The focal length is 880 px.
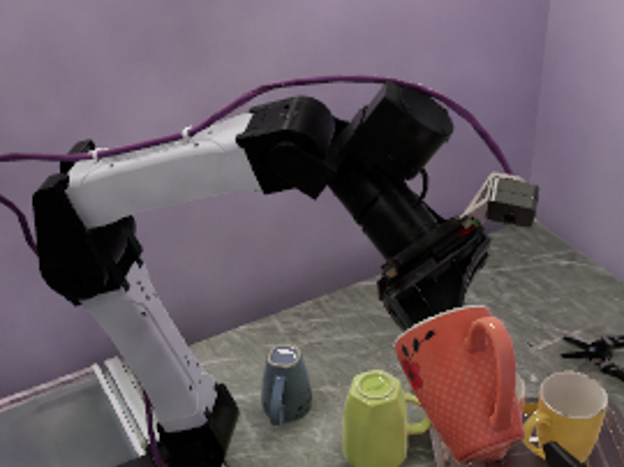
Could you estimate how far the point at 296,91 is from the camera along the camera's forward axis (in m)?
1.264

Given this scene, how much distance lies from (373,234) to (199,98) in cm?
52.1

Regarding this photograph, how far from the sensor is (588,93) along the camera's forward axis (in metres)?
1.360

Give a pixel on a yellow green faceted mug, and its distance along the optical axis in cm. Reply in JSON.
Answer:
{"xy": [377, 403], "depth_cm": 104.3}

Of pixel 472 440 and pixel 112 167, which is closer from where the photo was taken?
pixel 472 440

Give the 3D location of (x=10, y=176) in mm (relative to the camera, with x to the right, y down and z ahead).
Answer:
(-374, -70, 1126)

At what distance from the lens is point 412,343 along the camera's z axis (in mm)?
663

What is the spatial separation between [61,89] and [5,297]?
0.289m

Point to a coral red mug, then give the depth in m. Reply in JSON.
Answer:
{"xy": [463, 394], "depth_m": 0.639}

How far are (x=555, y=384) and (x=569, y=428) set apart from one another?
0.074 meters

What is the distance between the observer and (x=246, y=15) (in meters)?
1.178

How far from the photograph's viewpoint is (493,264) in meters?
1.448

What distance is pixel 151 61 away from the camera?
1148 mm

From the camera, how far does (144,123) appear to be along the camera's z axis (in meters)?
1.181

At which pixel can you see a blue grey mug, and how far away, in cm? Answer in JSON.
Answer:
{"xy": [283, 408], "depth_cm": 115.5}

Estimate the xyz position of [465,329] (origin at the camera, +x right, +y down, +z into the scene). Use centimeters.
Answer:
(11.6, 7.2, 65.3)

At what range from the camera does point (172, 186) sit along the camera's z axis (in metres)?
0.797

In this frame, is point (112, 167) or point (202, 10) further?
point (202, 10)

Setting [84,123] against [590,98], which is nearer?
[84,123]

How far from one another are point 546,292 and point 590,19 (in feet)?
1.404
